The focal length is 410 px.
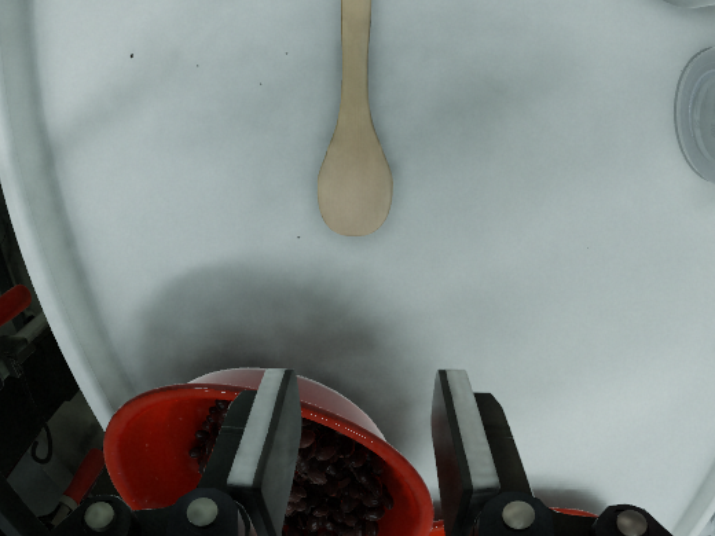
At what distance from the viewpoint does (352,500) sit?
20.7 cm

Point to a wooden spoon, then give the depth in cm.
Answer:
(356, 173), 15.8 cm

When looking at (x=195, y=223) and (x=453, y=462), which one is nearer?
(x=453, y=462)

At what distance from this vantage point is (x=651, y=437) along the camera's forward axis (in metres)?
0.218

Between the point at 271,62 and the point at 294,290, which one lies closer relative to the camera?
the point at 271,62

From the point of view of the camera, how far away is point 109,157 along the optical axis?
16.1 cm

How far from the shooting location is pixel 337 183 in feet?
0.524

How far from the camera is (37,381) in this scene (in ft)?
1.098

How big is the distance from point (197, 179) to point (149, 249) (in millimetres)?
44

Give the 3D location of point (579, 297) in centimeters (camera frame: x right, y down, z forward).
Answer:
(10.6, 1.5, 17.8)

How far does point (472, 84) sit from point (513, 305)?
0.099 m

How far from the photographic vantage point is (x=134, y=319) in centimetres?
19.3

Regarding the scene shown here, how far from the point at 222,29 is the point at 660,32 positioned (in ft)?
0.618

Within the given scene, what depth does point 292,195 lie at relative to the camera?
0.542 ft

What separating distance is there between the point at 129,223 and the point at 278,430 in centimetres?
14.2

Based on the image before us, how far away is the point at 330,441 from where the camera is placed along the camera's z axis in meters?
0.190

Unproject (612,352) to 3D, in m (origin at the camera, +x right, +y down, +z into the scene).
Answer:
(0.136, 0.047, 0.190)

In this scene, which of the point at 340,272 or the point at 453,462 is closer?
the point at 453,462
